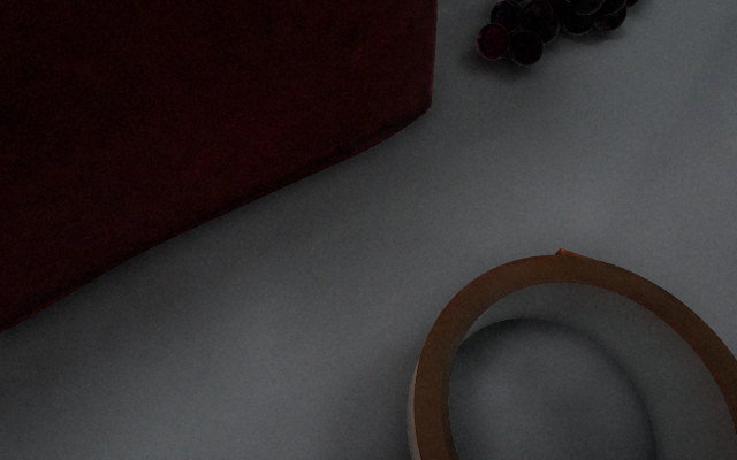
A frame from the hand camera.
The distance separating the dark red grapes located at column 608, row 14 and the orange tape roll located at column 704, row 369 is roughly 18.9 centimetres.
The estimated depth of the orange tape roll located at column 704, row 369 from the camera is 12.4 centimetres.
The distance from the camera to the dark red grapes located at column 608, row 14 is 23.0 centimetres.
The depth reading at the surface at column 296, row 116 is 17.0 centimetres.
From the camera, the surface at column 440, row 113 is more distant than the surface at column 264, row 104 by 6.4 centimetres.
